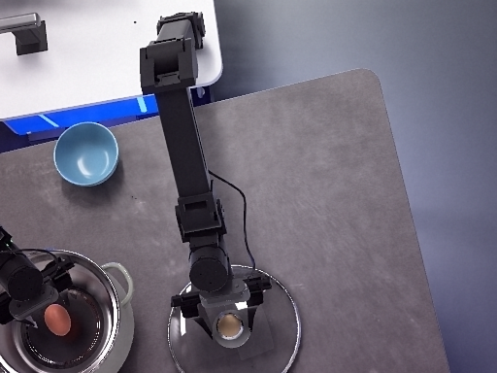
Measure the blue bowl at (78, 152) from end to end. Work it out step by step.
Real span ~ 11.5 cm
Endpoints: (53, 154), (118, 154)
Span in pixels = 118 - 53 = 65 px
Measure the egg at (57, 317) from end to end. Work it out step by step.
Real span ~ 5.3 cm
Endpoints: (57, 304), (57, 335)
Span in pixels = 335 - 304 = 31 px
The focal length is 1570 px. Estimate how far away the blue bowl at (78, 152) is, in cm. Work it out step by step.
Depth = focal length * real span / span in pixels = 1570 * 11.5 / 65 = 277.8 cm
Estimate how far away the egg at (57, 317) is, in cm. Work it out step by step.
Depth = focal length * real span / span in pixels = 1570 * 5.3 / 31 = 268.4 cm
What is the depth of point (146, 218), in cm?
281.1
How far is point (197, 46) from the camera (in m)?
2.745
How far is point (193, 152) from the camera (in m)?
2.498
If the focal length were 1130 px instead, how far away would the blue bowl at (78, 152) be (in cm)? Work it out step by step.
Depth = focal length * real span / span in pixels = 1130 * 11.5 / 65 = 199.9 cm
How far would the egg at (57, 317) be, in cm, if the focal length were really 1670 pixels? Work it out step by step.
Depth = focal length * real span / span in pixels = 1670 * 5.3 / 31 = 285.5 cm
